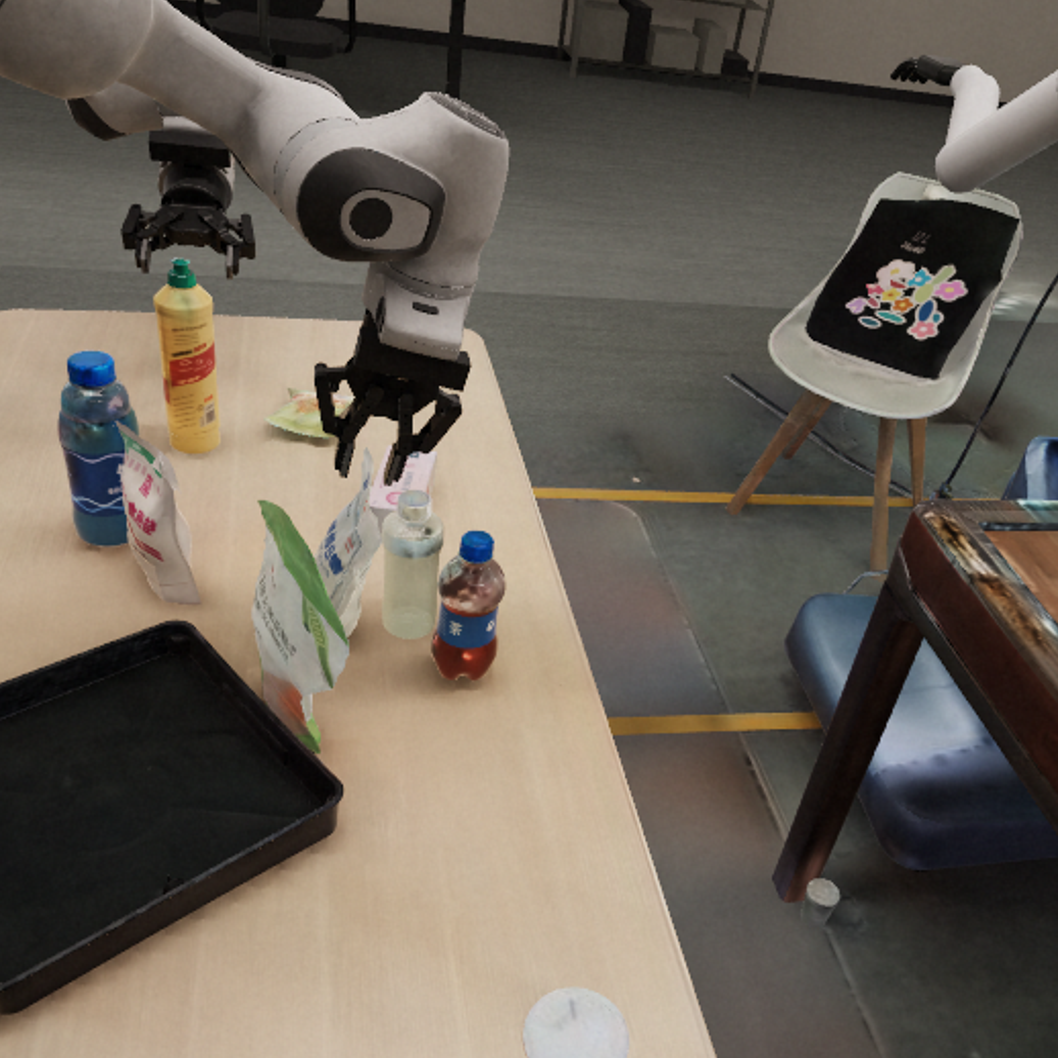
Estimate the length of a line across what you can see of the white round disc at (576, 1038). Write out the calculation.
Physical span: about 7.6 cm
Opposite edges: (523, 1038), (629, 1038)
Apparent span = 629 - 523 = 106 px
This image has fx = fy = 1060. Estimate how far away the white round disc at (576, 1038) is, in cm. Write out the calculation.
Distance = focal length * physical span / apparent span = 1060 * 7.6 / 106 = 76.0 cm
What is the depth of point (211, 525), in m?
1.17
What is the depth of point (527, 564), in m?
1.20
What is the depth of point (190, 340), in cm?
118.9
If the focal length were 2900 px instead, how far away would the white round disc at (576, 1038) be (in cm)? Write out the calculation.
Distance = focal length * physical span / apparent span = 2900 * 7.6 / 106 = 207.9 cm
